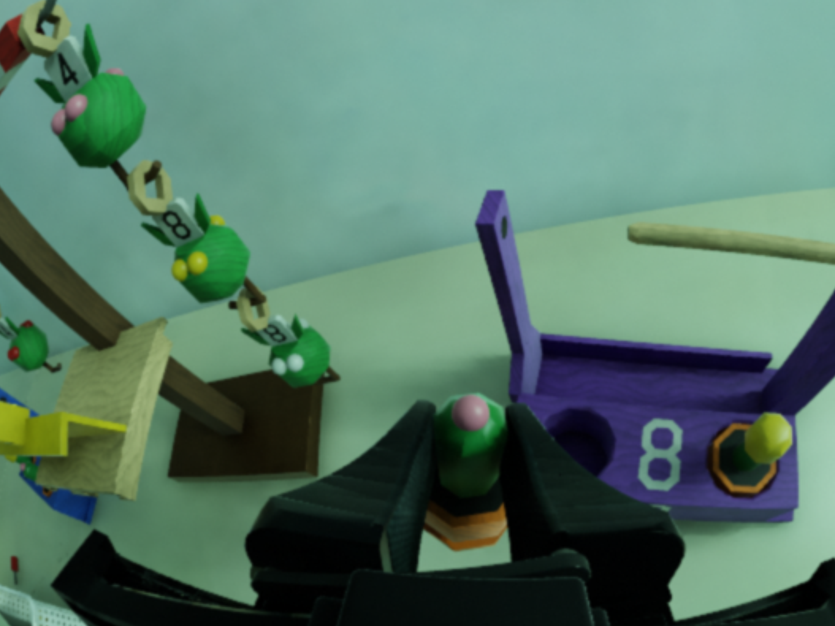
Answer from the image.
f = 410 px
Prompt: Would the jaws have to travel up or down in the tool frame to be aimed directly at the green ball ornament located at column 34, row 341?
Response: down

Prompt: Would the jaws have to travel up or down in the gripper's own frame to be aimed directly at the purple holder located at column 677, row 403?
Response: down

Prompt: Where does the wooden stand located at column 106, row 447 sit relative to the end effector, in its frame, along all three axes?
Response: left 192mm, down 42mm and forward 10mm

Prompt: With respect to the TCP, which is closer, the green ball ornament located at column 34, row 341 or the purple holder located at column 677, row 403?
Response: the purple holder

